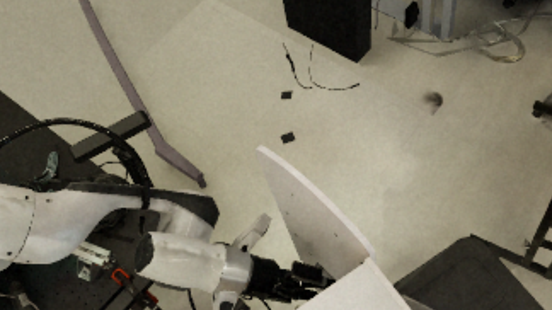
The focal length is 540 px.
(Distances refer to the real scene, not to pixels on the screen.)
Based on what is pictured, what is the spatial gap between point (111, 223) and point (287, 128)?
1.132 m

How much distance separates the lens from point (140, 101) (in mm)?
2547

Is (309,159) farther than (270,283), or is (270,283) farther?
(309,159)

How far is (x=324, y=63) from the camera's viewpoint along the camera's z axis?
2.580m

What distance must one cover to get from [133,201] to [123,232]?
517mm

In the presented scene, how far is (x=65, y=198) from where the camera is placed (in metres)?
0.901

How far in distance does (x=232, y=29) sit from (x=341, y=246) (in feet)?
6.992

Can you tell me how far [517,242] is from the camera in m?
1.939

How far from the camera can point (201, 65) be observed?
271.3 cm

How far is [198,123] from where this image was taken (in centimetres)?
253.6

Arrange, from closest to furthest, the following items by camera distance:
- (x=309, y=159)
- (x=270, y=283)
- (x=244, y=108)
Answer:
(x=270, y=283)
(x=309, y=159)
(x=244, y=108)

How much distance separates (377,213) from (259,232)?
1229 mm

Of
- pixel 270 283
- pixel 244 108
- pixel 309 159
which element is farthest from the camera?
pixel 244 108

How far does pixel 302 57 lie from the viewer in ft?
8.616

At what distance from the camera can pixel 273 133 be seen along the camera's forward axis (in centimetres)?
242.8

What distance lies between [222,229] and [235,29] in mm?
1066

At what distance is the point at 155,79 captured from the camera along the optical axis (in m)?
2.720

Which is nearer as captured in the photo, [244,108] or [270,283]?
[270,283]

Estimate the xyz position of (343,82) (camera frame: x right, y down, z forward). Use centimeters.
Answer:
(31.0, -32.9, 250.2)

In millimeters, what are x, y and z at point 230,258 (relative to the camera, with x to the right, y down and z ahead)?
(-76, 178, 944)

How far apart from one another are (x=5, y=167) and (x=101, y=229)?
1.253ft

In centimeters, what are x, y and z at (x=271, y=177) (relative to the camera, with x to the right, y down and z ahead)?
(-0.5, 3.8, 89.1)
